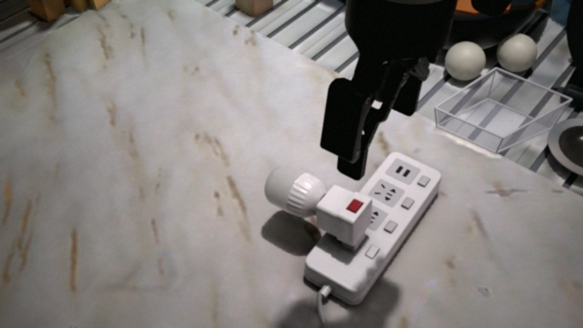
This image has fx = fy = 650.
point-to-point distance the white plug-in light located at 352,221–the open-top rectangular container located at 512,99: 38 centimeters
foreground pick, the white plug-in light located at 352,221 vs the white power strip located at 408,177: The white plug-in light
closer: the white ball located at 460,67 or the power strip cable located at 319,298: The power strip cable
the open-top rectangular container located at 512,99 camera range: 91 centimeters
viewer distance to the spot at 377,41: 43 centimeters
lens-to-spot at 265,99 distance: 93 centimeters
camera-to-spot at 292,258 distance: 74 centimeters
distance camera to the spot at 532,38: 104 centimeters
